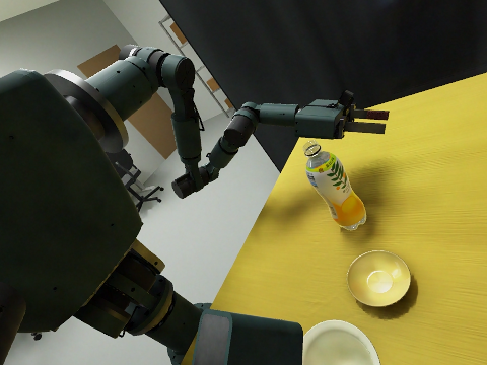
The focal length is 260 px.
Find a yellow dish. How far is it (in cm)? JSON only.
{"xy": [383, 284], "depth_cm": 41.6}
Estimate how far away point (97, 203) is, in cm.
42.5
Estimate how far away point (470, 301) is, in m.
0.343
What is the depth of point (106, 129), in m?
0.476
